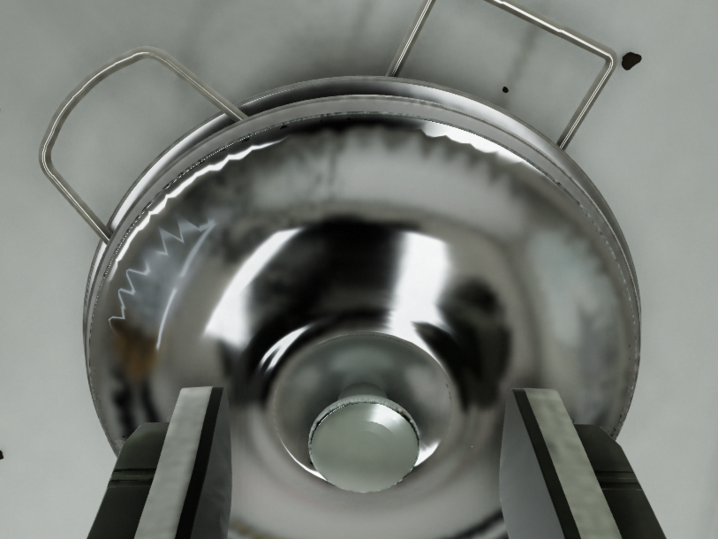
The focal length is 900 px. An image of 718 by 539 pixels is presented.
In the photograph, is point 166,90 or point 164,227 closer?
point 164,227

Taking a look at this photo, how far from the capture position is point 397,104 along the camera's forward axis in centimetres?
14.1

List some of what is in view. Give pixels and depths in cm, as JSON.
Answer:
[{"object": "metal pot", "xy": [94, 77], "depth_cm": 14.1}]

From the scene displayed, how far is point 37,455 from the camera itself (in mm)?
217

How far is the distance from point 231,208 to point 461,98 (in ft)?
0.135

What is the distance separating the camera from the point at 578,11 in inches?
6.98

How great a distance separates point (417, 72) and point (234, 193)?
0.057m

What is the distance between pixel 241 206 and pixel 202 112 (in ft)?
0.162

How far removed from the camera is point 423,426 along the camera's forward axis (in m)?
0.153

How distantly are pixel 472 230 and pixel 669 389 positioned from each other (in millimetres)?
95

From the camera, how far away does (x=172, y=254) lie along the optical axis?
0.146 m

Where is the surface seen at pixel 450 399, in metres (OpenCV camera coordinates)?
(0.015, 0.022, 0.149)

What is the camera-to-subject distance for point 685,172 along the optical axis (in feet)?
0.627

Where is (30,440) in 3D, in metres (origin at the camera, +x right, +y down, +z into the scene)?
(-0.079, 0.041, 0.216)

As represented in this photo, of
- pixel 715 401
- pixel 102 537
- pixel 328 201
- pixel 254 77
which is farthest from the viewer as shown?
pixel 715 401

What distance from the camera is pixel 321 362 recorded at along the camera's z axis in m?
0.148

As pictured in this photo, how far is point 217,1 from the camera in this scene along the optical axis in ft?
0.575

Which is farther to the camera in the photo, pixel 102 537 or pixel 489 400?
pixel 489 400
